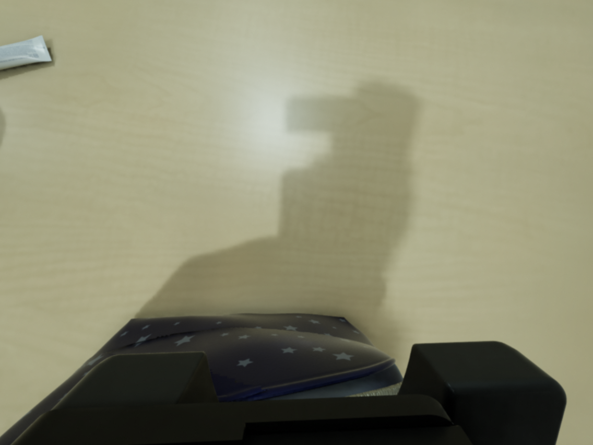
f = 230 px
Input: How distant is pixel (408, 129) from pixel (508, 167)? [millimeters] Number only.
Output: 100
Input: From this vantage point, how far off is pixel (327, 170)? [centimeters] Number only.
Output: 21.6
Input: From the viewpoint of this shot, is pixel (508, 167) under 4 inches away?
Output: No
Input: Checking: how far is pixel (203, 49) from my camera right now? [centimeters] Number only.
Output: 23.1
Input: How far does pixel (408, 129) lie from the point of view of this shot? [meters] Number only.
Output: 0.224
